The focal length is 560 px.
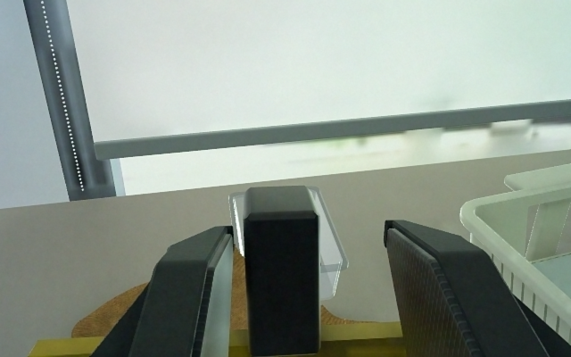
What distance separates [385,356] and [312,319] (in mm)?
19

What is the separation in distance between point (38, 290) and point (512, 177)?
408 millimetres

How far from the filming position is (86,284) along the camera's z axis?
1.617ft

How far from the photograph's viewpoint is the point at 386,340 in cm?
11.1

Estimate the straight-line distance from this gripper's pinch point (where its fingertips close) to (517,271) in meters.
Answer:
0.277

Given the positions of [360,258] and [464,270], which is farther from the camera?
[360,258]

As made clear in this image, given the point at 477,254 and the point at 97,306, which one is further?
the point at 97,306

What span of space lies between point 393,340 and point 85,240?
49.1 centimetres

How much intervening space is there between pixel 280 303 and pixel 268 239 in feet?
0.042

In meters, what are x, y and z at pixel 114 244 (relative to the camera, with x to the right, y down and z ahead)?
(-0.166, 0.065, 0.543)

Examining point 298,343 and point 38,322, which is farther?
point 38,322

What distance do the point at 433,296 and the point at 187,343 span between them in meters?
0.035

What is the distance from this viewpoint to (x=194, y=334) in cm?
6.7

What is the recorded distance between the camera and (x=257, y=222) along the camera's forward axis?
0.325ft

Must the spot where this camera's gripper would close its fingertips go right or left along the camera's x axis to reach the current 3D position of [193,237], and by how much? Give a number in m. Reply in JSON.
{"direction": "left", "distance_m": 0.021}

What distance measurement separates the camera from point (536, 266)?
44.3cm

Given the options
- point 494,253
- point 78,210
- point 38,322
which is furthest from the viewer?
point 78,210

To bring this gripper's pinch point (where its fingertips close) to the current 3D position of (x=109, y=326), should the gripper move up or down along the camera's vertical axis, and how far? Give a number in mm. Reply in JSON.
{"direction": "down", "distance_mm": 98}

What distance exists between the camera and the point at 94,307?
1.534 feet

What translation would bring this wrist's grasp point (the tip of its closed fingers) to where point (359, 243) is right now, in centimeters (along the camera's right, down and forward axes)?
(6.7, 5.2, 43.3)

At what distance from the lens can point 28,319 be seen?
45.5 centimetres

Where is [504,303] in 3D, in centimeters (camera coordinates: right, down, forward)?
(2.7, 1.6, 7.0)

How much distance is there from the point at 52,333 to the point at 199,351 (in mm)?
427

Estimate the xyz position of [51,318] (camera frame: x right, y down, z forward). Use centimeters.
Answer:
(-19.2, 11.4, 45.7)

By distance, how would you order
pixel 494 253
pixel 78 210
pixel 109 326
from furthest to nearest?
1. pixel 78 210
2. pixel 109 326
3. pixel 494 253

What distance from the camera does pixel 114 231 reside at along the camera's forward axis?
56.2 centimetres

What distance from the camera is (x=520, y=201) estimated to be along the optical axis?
1.365ft
